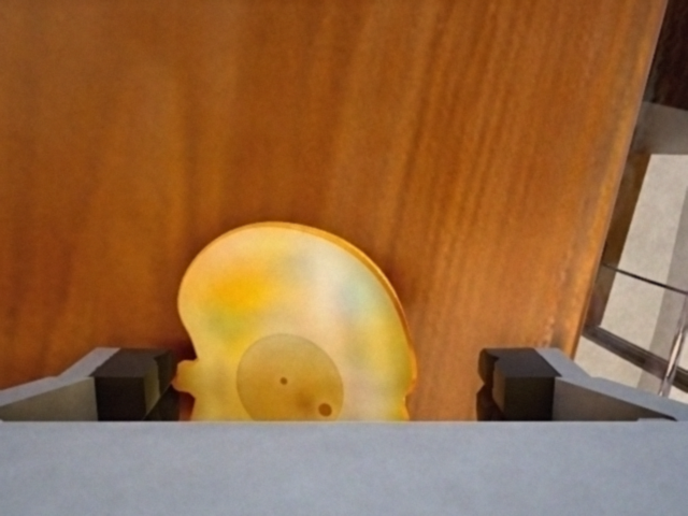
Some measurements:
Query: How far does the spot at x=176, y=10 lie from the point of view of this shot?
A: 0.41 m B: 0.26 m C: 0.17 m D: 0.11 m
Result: D
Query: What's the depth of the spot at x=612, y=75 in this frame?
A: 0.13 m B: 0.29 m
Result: A
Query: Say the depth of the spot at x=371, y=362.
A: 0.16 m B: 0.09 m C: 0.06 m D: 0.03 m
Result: B
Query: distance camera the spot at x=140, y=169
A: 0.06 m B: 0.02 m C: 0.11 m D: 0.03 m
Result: C
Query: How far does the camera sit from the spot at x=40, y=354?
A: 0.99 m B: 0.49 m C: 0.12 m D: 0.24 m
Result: C
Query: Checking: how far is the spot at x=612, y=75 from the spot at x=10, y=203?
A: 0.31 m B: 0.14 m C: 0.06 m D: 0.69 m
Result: B
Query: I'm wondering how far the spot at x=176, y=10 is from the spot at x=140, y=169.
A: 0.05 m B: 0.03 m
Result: B
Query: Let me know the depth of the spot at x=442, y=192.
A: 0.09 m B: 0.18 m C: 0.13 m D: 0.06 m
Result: C
